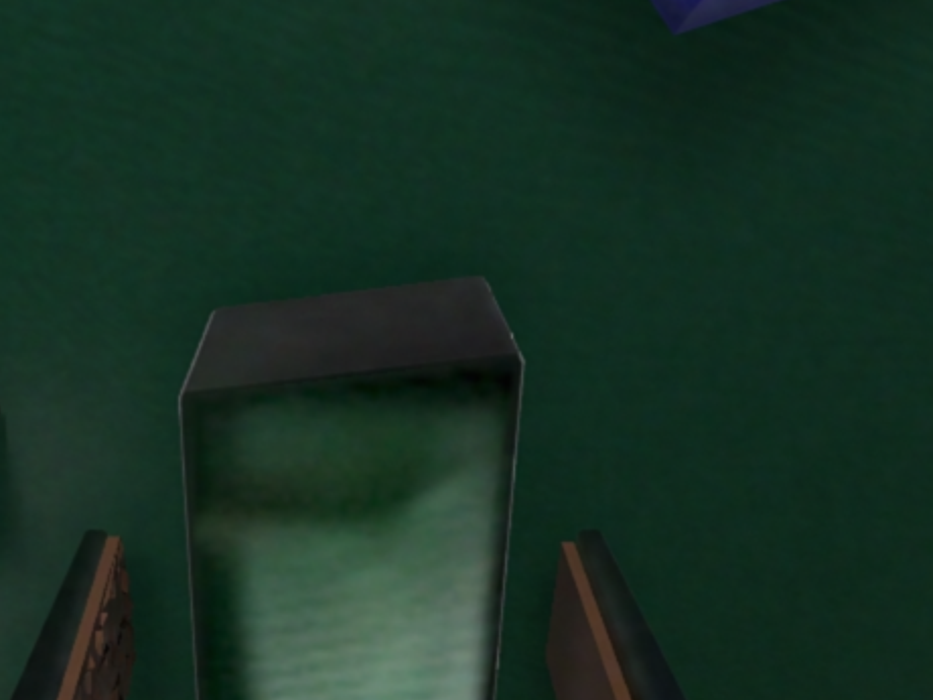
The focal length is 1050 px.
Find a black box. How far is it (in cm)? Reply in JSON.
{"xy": [366, 694], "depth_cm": 15.7}
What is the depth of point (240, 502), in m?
0.143
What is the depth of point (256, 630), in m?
0.152
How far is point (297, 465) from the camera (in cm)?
14.0
